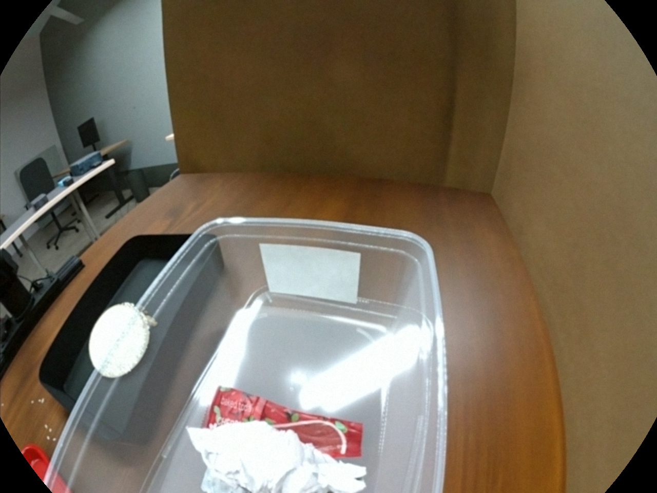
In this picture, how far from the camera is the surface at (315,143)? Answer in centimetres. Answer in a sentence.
The depth is 49.3 cm.

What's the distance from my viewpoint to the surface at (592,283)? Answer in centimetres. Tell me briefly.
14.2 cm.

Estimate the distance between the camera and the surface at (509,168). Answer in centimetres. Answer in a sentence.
I'd say 35.3 cm.

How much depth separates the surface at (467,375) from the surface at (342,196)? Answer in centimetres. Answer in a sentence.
The surface at (342,196) is farther by 26.3 cm.

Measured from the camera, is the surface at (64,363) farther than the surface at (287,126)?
no

